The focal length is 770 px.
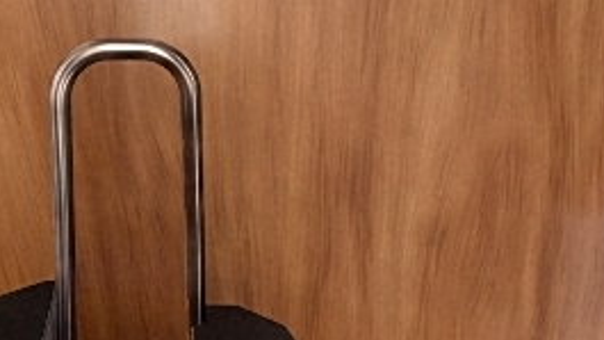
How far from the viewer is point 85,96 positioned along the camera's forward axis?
0.131 metres

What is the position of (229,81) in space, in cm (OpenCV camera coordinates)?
(-1.3, -1.6, 13.5)

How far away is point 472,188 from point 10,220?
86 millimetres

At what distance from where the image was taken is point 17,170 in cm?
13.3

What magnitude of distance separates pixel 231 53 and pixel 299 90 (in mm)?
14

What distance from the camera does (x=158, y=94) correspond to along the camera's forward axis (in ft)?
0.438

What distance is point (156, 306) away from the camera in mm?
148

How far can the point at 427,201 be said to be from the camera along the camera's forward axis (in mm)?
151

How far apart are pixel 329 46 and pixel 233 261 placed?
0.145ft

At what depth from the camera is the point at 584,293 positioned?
0.164m

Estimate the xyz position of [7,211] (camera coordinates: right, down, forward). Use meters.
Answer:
(-0.054, 0.008, 0.136)

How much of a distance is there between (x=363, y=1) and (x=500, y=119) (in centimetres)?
3.4

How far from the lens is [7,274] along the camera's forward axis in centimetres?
14.0

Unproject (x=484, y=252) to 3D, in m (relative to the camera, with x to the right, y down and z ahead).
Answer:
(0.034, 0.016, 0.157)

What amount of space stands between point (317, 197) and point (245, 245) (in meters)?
0.016

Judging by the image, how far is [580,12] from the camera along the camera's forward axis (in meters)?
0.143

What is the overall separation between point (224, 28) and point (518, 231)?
2.72 inches

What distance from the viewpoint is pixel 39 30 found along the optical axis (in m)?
0.126
